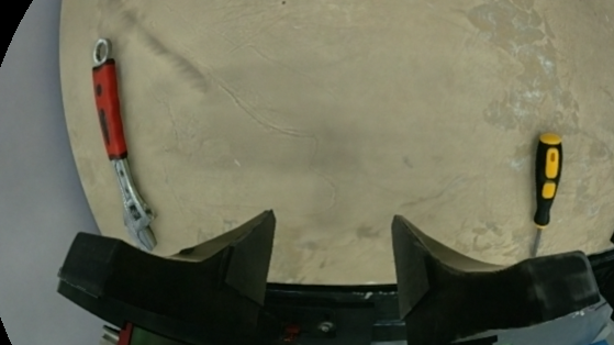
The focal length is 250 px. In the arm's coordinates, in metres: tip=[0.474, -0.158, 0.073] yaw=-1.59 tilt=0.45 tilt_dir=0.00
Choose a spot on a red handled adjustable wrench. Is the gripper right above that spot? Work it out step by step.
Red handled adjustable wrench: at (107, 92)
Going straight down, the gripper lands at: (338, 168)
Offset right in the picture ~ -0.229 m
Offset up in the picture ~ 0.091 m
Picture right, in the arm's axes = (cos(yaw), sin(yaw)) = (cos(-1.59), sin(-1.59)) = (-0.019, -1.000)
Picture up, in the arm's axes = (-sin(yaw), cos(yaw)) = (1.000, -0.019)
Move = offset right * picture right + offset up * picture up = -0.229 * (-0.019, -1.000) + 0.091 * (1.000, -0.019) = (0.095, 0.227) m
Target = tip + move = (0.474, -0.158) + (0.095, 0.227) = (0.569, 0.069) m
Length of the move = sqrt(0.095**2 + 0.227**2) = 0.246 m
Lined up (within 0.02 m)? 0.246 >= 0.02, so no
